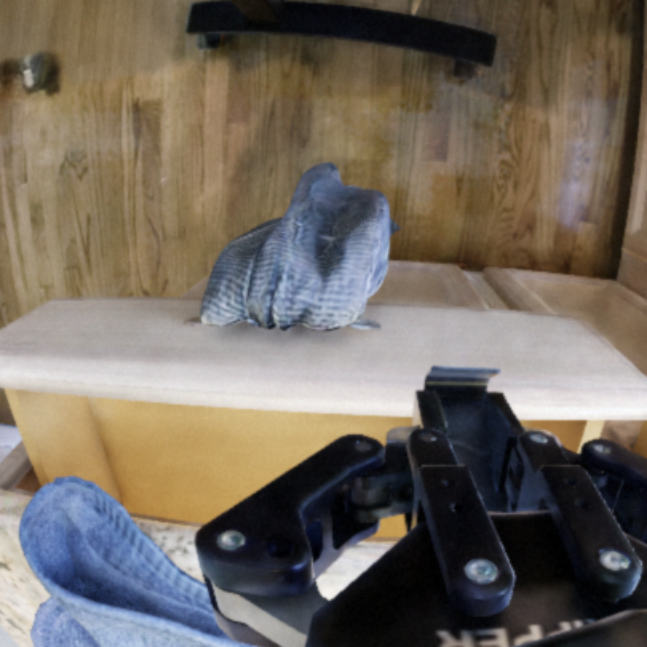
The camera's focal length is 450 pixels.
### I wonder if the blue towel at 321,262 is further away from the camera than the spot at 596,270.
no

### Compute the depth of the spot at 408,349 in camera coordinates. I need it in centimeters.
25.3 centimeters

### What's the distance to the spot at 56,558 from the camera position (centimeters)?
19.6 centimeters

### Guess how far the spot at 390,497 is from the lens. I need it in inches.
4.5 inches

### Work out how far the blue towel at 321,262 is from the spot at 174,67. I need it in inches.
38.3 inches

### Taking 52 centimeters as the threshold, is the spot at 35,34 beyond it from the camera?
yes

